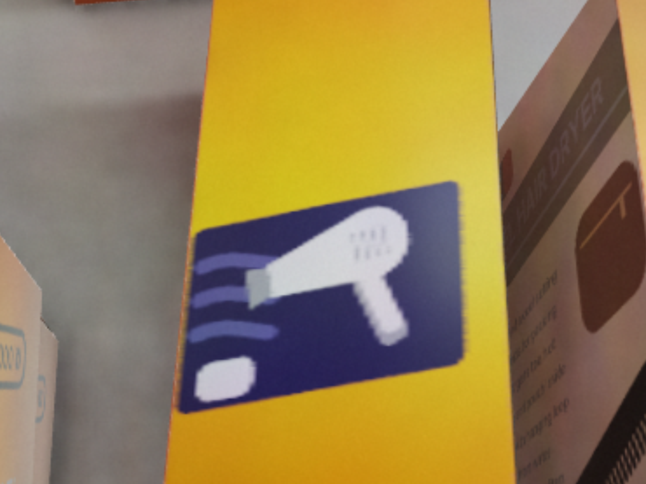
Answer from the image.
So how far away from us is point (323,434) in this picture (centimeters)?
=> 12.2cm
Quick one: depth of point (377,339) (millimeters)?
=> 126mm
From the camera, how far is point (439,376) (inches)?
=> 4.8in
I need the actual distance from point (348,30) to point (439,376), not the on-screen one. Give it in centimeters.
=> 6.8cm
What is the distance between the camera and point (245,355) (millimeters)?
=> 128mm
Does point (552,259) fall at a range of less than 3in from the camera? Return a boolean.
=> False
